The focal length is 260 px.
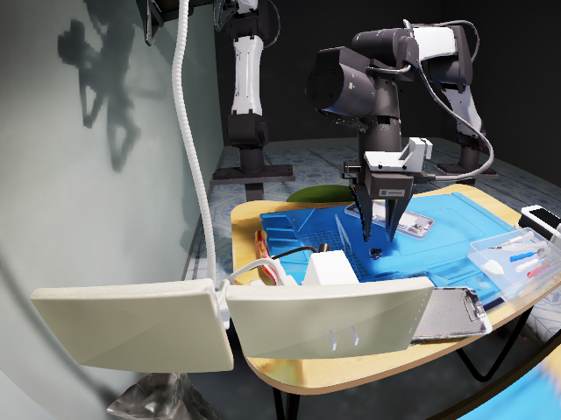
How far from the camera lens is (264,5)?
0.50 m

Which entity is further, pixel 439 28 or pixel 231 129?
pixel 231 129

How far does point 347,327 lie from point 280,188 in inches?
72.71

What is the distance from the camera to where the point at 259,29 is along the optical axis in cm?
50.9

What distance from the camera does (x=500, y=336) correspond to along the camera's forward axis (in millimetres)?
560

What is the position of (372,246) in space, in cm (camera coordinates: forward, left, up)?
(35.9, -13.1, -5.2)

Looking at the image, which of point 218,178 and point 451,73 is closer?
point 451,73

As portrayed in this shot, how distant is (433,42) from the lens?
1.019 ft

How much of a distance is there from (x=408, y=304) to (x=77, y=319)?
191 mm

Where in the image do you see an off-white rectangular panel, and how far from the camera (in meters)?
(173, 326), 0.118 meters

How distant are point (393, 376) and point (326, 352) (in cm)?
59.5

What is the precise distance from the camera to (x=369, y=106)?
10.45 inches

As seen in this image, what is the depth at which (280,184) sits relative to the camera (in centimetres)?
206.5

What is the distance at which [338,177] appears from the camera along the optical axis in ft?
7.08

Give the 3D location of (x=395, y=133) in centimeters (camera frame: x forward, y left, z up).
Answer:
(28.7, -13.8, 9.2)

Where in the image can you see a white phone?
(543,215)

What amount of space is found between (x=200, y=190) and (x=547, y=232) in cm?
51.5

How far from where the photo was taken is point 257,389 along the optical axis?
555mm

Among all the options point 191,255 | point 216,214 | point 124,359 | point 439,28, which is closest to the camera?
point 124,359
